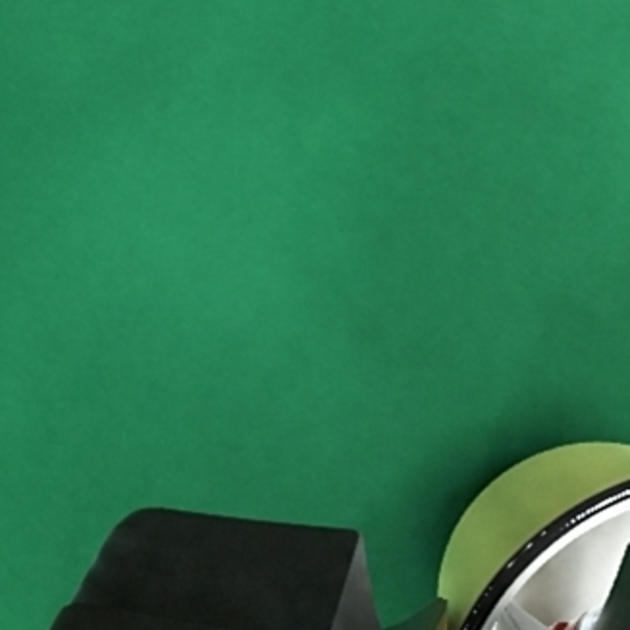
The distance from the camera to point 503,12 is 8.5 in.
Point 488,153 has a depth from the camera of 8.4 in.
For point 110,216 versus point 603,563, closer to the camera is point 603,563.
The distance between the lens and point 301,449 is 8.5 in.
